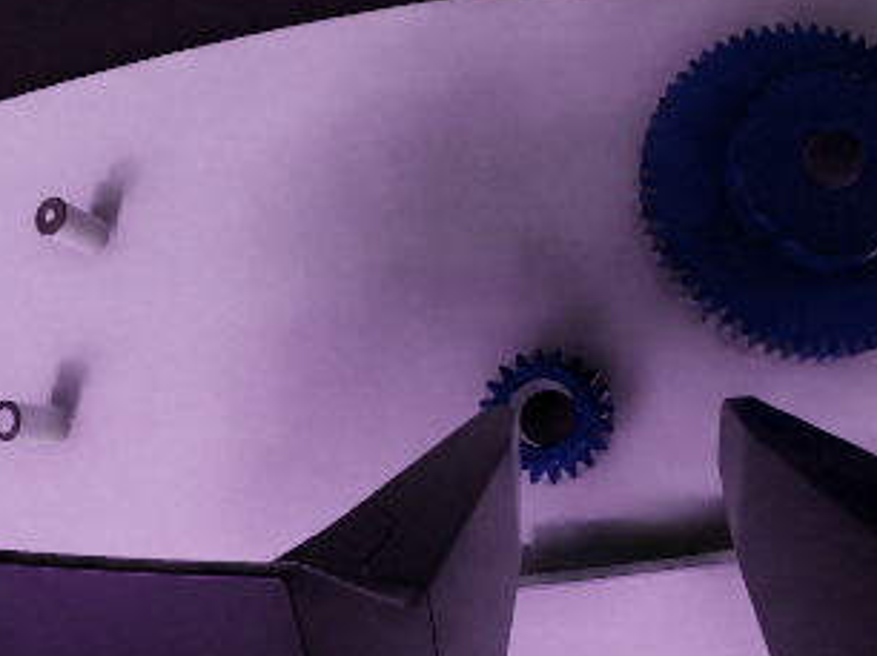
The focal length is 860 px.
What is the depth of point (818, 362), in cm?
14.9
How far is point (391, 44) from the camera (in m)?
0.160
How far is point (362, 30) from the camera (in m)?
0.161
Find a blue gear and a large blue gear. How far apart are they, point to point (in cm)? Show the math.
Blue gear: at (583, 399), depth ~ 12.9 cm
Large blue gear: at (786, 253), depth ~ 13.7 cm
Gap across the image ~ 4.1 cm
Depth gap = 13.7 - 12.9 = 0.8 cm
Straight-line distance = sqrt(gap across the image**2 + depth gap**2) = sqrt(4.1**2 + 0.8**2) = 4.2 cm
